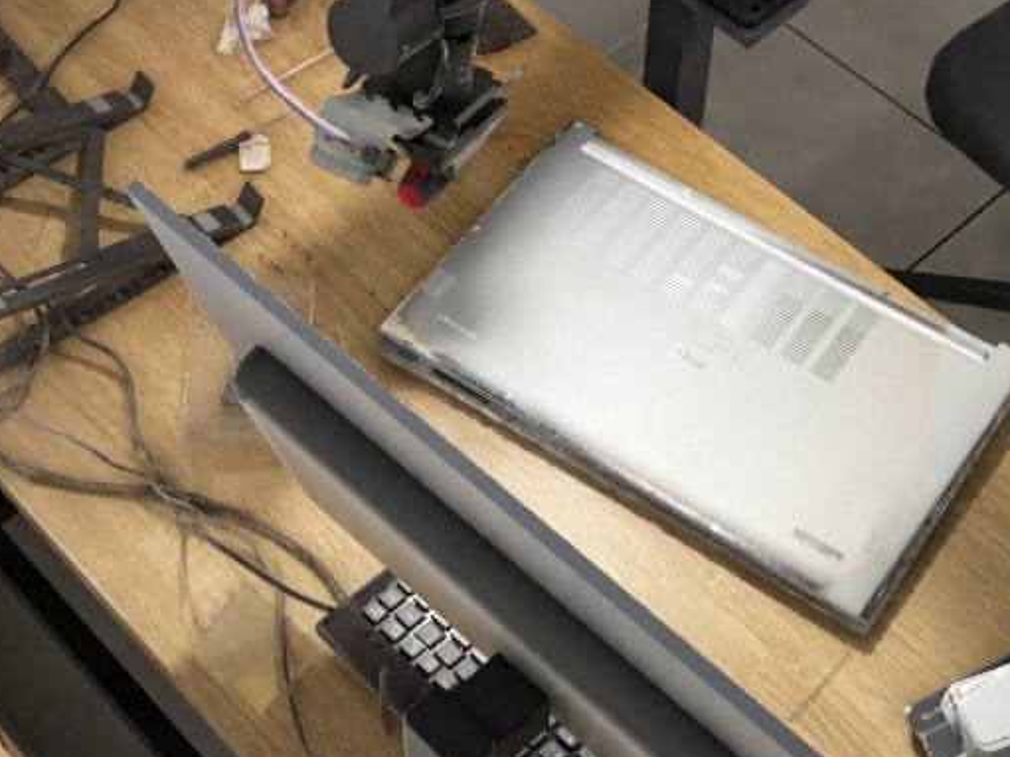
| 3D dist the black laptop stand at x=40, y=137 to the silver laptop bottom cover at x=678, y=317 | 1.7 ft. |
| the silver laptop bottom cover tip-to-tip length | 1.3 ft. |
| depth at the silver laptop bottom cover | 5.2 ft. |
